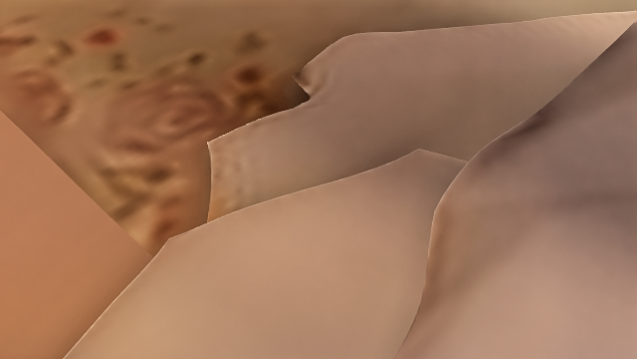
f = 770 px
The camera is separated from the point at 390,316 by 7.6 inches.
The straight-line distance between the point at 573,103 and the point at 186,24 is 6.2 inches.
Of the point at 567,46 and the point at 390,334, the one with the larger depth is the point at 567,46.
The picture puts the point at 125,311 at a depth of 7.9 inches.
